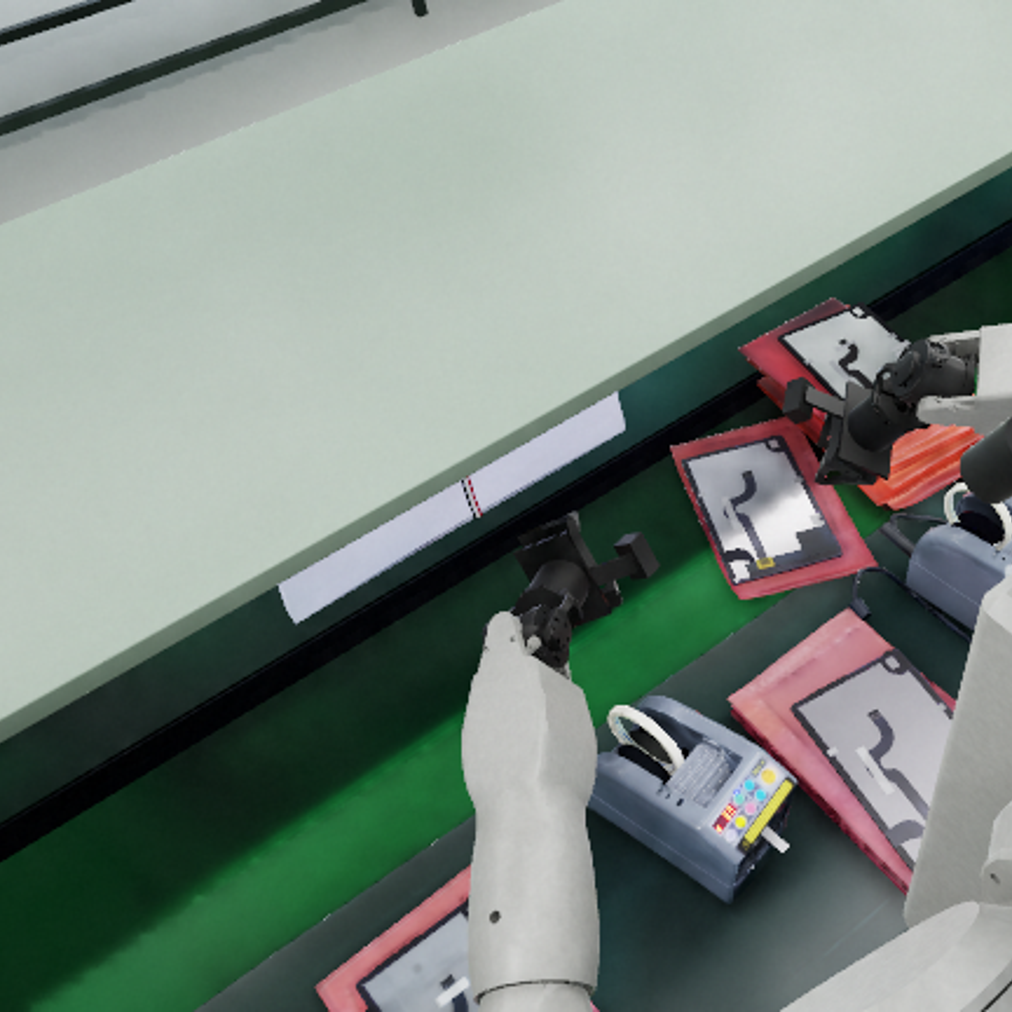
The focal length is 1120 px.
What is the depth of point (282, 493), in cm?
89.0
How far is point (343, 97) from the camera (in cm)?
131.0
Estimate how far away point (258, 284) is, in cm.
107.6
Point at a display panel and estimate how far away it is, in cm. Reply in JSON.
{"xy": [762, 488], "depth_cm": 152.9}
